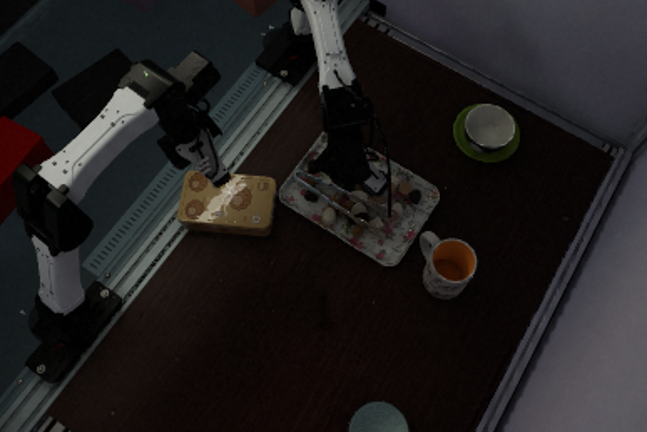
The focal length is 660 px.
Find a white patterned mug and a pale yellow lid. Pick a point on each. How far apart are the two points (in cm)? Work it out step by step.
White patterned mug: at (450, 258), depth ~ 137.8 cm
Pale yellow lid: at (204, 200), depth ~ 137.3 cm
Offset across the image ~ 52.6 cm
Depth offset = 137.8 - 137.3 = 0.5 cm
Total distance = sqrt(offset across the image**2 + depth offset**2) = sqrt(52.6**2 + 0.5**2) = 52.6 cm
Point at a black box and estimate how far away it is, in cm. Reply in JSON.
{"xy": [20, 84], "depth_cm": 147.1}
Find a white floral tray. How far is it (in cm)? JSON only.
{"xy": [291, 190], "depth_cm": 144.6}
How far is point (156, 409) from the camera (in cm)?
125.2
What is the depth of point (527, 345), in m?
1.342
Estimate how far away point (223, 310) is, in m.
1.335
